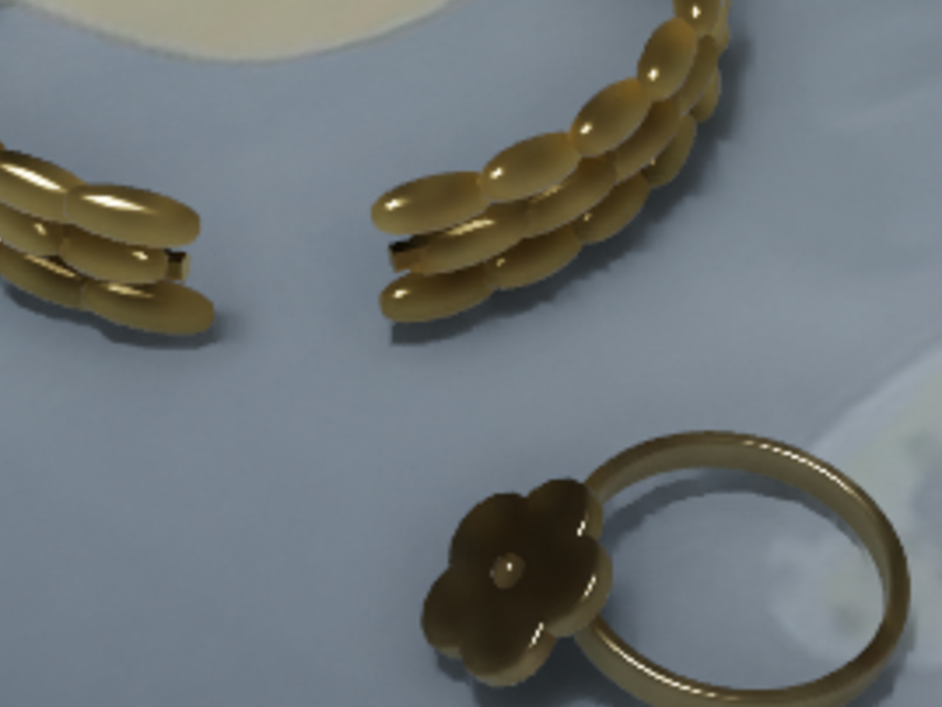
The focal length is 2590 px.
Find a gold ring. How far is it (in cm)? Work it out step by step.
Pixel: (537, 547)
Edges: (456, 529), (909, 612)
Size in the image = √((909 - 456)² + (612 - 529)²) = 461 px
Actual size ≈ 2.5 cm
Depth = focal length × actual size / size in the image = 2590 × 2.5 / 461 = 14.0 cm
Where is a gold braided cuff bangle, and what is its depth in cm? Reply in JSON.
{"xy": [471, 211], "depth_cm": 15.0}
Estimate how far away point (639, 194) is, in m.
0.161
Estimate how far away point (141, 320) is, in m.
0.152
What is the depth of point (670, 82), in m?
0.157
